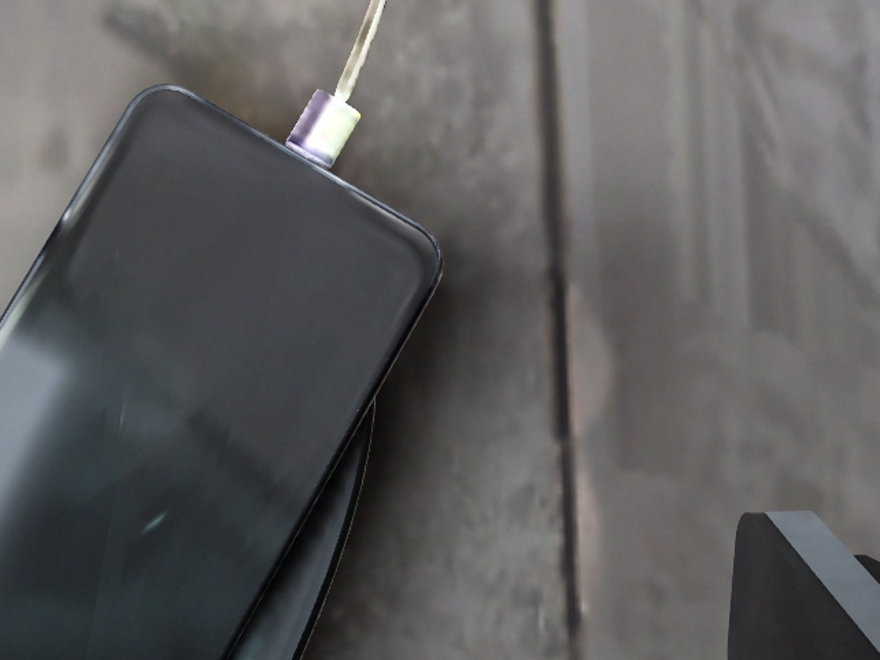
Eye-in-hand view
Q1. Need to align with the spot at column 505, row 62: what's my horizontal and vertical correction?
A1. right 38 mm, up 48 mm

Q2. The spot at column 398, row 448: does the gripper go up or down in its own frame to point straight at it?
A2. down

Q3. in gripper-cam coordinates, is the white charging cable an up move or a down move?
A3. up

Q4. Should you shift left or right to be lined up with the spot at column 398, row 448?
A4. right

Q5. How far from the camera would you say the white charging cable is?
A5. about 274 mm

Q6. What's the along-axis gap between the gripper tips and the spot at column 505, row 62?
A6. about 182 mm

